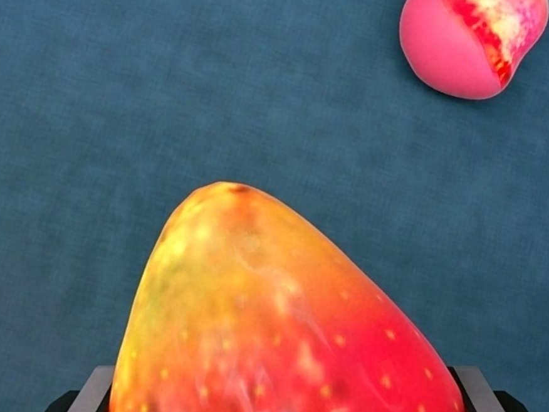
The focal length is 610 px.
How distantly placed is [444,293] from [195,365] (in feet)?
0.93

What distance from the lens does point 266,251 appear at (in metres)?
0.10

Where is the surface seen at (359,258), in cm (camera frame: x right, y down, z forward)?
(5.0, 3.1, 35.4)

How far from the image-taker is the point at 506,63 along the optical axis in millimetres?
316

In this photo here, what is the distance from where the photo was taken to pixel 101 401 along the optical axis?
0.367 feet

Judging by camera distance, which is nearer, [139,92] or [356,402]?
[356,402]

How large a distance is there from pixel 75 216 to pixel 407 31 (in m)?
0.21

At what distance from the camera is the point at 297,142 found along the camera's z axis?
0.36m

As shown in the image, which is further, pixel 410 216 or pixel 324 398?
pixel 410 216

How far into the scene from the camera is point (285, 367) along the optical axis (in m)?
0.09

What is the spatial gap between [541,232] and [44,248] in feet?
0.96

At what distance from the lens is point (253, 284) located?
0.10 m

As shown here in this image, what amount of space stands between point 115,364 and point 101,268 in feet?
0.17

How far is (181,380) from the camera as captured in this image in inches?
3.90

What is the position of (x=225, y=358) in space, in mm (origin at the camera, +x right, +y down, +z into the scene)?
(-8, 24, 96)

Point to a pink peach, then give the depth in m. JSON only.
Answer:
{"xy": [468, 32], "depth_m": 0.309}

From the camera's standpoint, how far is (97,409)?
10.9 centimetres

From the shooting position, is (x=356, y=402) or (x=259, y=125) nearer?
(x=356, y=402)
